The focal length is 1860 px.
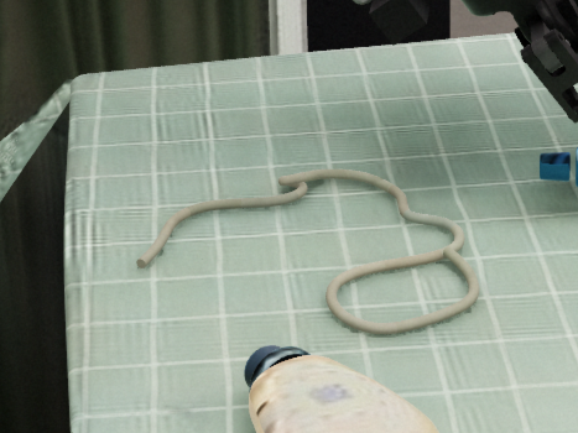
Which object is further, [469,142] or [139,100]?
[139,100]

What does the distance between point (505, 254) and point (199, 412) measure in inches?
9.57

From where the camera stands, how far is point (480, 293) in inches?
43.41

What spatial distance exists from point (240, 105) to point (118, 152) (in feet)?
0.360

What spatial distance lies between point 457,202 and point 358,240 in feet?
0.264

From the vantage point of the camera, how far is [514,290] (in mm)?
1105

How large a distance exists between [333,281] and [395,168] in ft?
0.549

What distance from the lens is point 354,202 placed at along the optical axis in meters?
1.213

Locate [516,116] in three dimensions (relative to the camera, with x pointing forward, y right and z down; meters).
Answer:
(1.318, 0.161, -0.070)

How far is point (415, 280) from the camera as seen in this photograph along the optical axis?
1120 millimetres

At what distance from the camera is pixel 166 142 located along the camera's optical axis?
4.280ft

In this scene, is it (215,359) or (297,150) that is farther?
(297,150)

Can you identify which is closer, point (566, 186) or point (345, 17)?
point (566, 186)

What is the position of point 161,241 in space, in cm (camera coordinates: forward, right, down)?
(116.3, -8.0, 1.6)

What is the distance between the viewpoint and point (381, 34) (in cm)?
270.0

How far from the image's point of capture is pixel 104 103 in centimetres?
136.9

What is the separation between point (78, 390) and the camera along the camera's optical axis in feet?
3.372

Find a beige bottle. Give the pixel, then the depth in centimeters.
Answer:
(298,420), 92.3 centimeters
